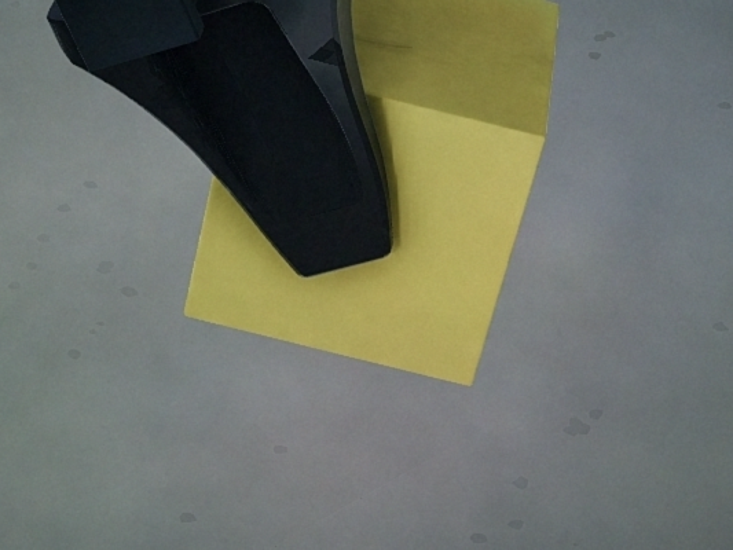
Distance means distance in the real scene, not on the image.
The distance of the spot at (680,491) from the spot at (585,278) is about 8 centimeters.
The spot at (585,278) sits 58 centimeters from the camera.
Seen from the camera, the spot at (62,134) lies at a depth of 62 centimeters.
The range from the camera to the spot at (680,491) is 52 centimeters.
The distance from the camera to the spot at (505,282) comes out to 58 centimeters.
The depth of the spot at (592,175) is 61 centimeters.
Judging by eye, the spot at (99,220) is 59 centimeters from the camera.
